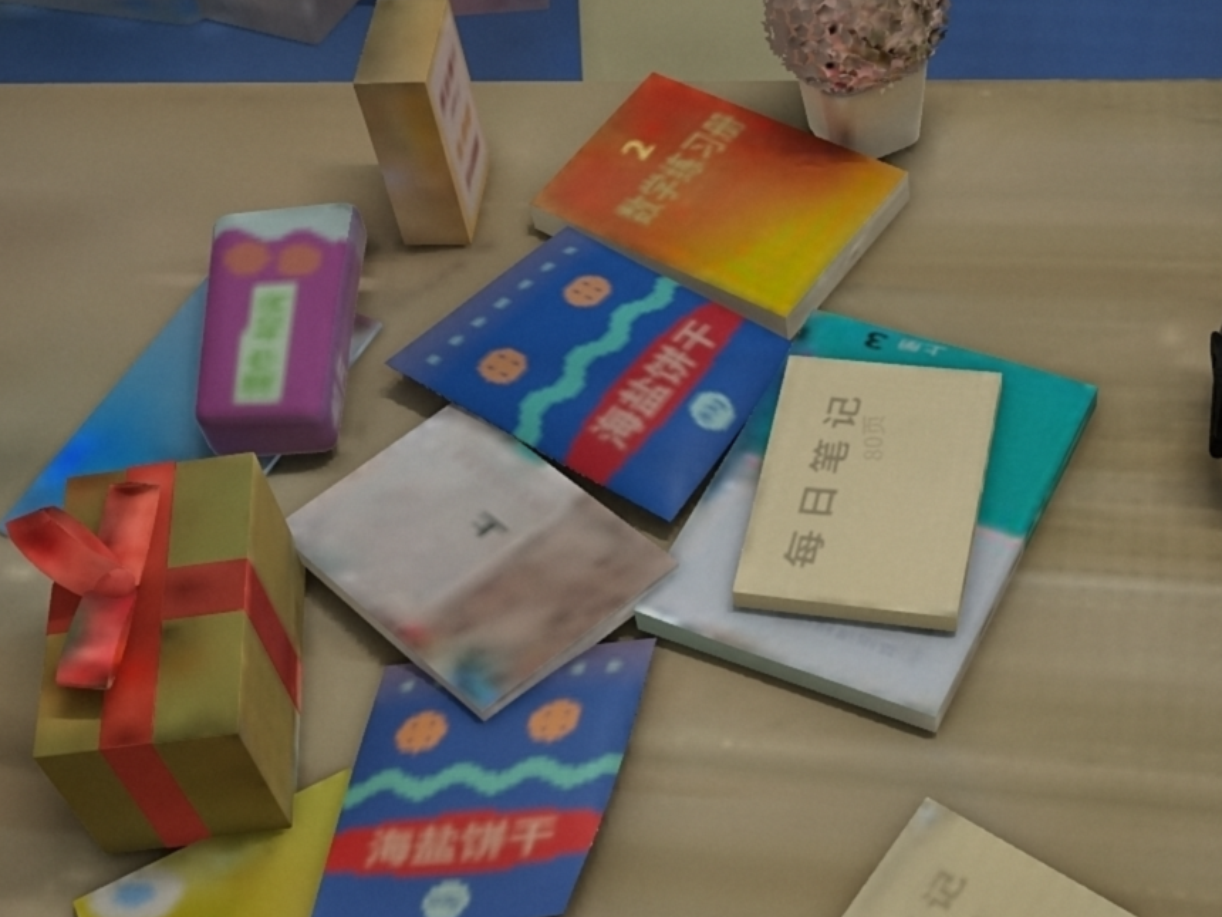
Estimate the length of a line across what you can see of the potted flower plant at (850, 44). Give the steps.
Actual size ≈ 11.7 cm
Endpoints: (770, 44), (937, 44)
Size in pixels = 937 − 770 = 167 px
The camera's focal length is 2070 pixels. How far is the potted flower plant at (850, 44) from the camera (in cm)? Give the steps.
Depth = focal length × actual size / size in pixels = 2070 × 11.7 / 167 = 145.0 cm
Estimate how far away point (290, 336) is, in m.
1.44
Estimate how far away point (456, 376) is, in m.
1.42
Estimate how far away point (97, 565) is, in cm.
123.2
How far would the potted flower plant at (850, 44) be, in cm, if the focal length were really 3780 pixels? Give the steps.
Depth = focal length × actual size / size in pixels = 3780 × 11.7 / 167 = 264.8 cm
